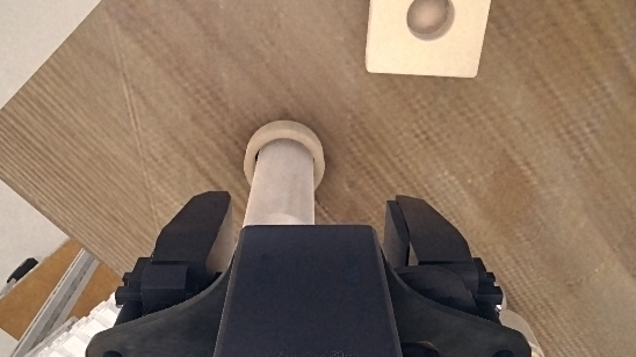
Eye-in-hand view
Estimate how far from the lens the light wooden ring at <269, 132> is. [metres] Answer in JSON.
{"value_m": 0.273}
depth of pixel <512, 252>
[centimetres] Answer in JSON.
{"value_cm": 32.5}
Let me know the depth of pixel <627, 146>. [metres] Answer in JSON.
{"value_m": 0.300}
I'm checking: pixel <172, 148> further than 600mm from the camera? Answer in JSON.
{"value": false}
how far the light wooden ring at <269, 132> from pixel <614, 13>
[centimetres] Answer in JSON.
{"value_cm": 17.9}
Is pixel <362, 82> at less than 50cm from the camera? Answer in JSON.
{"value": true}
